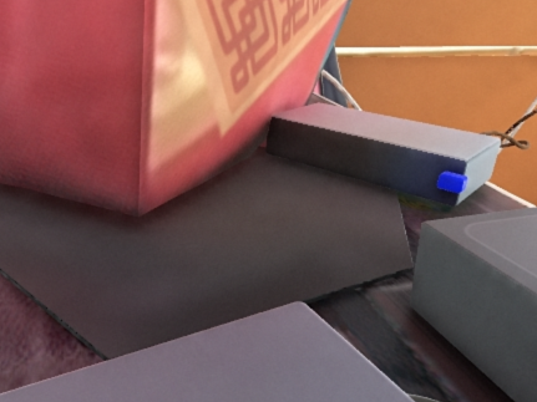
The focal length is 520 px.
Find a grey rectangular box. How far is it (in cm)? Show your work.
Position in the image: (330, 132)
Opposite edges: (268, 130), (491, 175)
Span in pixels = sqrt((491 - 268)^2 + (175 - 130)^2) = 227 px
True span ≈ 15.2 cm
Distance from the camera = focal length * true span / span in pixels = 520 * 15.2 / 227 = 34.8 cm
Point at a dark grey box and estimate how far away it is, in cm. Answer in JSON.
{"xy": [476, 327], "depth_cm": 19.1}
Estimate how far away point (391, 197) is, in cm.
33.2
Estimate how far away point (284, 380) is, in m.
0.123
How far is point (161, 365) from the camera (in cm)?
12.7
